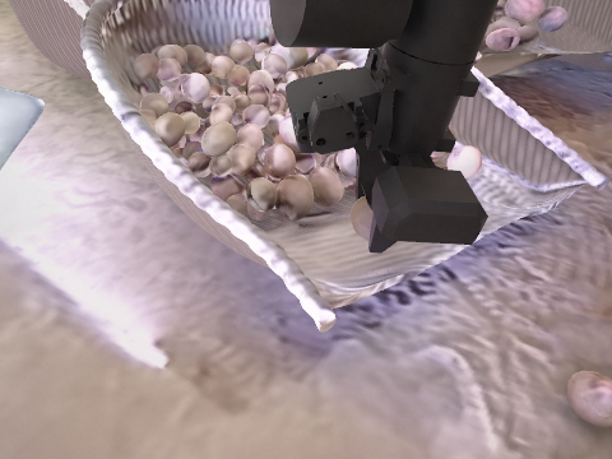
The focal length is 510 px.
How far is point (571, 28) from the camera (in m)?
0.963
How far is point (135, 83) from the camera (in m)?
0.656
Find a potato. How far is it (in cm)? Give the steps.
Pixel: (505, 35)
Edges: (486, 39), (519, 39)
Size in the image = 519 - 486 = 33 px
True size ≈ 5.5 cm
Distance from the camera = focal length · true size / size in the image = 510 · 5.5 / 33 = 85.0 cm
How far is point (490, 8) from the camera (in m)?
0.285
